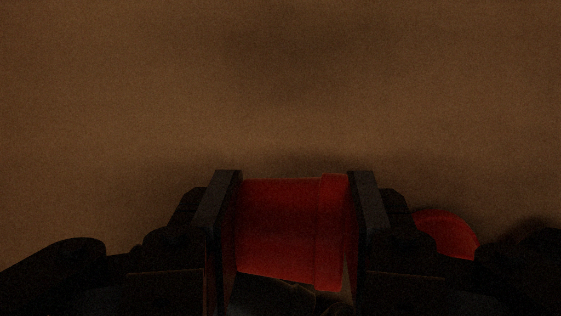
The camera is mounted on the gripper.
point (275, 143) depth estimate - 18.4 cm
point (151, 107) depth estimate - 18.0 cm
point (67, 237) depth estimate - 19.3 cm
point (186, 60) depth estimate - 17.6 cm
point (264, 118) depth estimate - 18.1 cm
